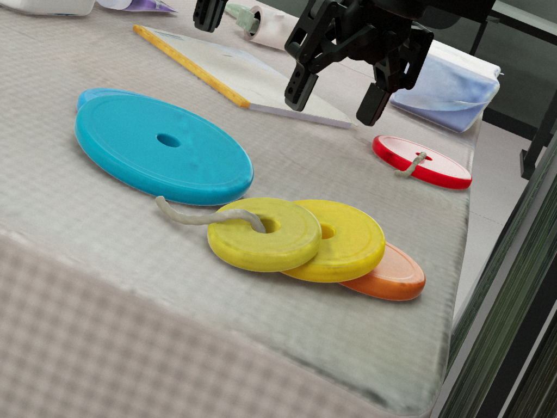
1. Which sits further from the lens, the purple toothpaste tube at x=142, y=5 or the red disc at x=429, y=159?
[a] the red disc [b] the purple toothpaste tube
b
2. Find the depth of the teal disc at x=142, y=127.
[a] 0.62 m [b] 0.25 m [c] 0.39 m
a
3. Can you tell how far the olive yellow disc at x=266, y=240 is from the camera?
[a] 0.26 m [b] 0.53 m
b
